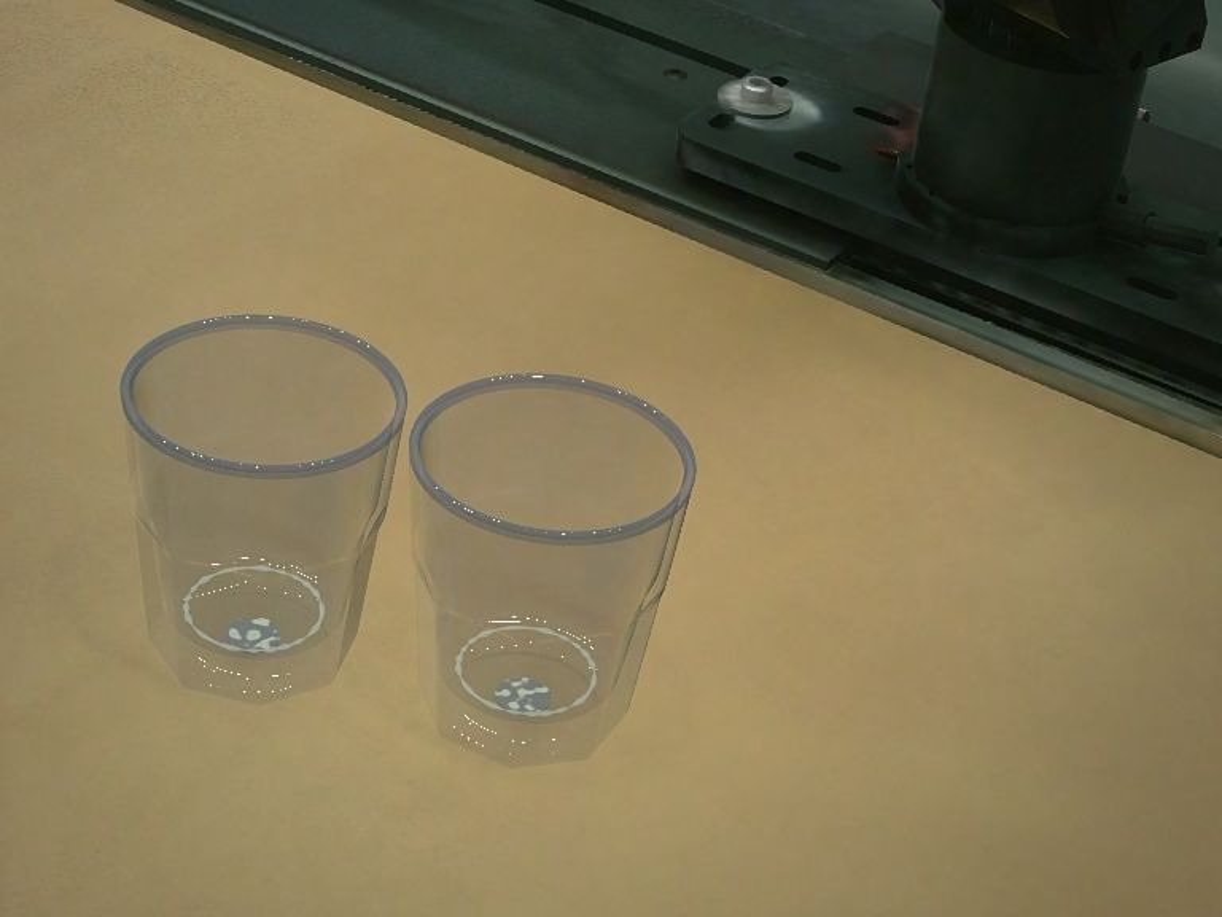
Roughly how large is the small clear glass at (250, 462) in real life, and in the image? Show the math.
Actual size ≈ 8.9 cm
Opposite edges: (205, 693), (279, 315)
Size in pixels = √((279 − 205)² + (693 − 315)²) = 385 px
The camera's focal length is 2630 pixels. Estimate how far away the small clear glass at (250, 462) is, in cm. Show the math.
Distance from the camera = focal length × actual size ÷ size in pixels = 2630 × 8.9 ÷ 385 = 60.8 cm
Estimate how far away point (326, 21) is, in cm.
89.0
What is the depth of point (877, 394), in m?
0.750
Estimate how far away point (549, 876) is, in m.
0.570
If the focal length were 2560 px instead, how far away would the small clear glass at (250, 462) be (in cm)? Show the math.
Distance from the camera = focal length × actual size ÷ size in pixels = 2560 × 8.9 ÷ 385 = 59.2 cm
